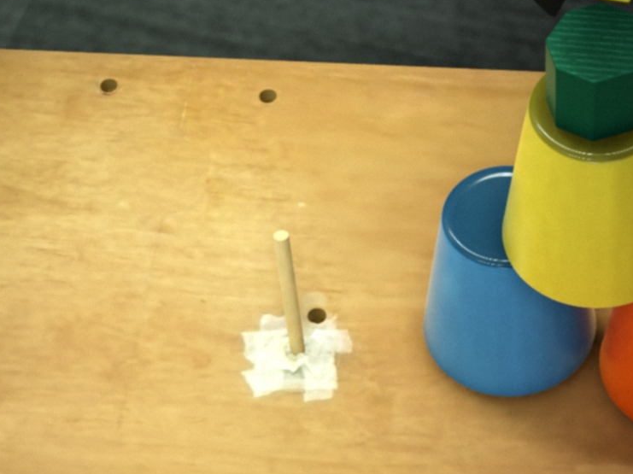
<question>the wooden stick seen at (284, 361) or the green block seen at (583, 44) nearer to camera</question>
<answer>the green block</answer>
<question>the spot at (477, 235) or the spot at (73, 158) nearer to camera</question>
<answer>the spot at (477, 235)</answer>
<question>How far does the spot at (463, 107) lie from the point of view of this shot?</question>
<answer>1105 millimetres</answer>
